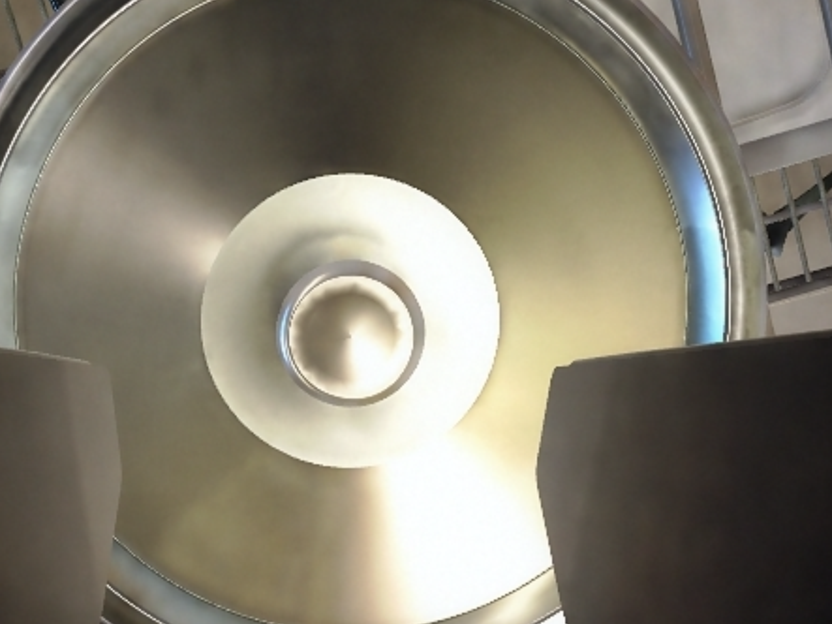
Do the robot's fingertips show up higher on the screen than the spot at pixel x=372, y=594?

Yes.

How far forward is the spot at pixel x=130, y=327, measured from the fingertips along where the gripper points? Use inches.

About 1.9 inches.

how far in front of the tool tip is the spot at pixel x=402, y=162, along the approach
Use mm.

55 millimeters.

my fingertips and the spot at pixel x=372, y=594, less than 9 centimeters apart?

Yes

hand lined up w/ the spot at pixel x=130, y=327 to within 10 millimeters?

No

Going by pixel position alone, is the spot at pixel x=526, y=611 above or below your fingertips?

Below.

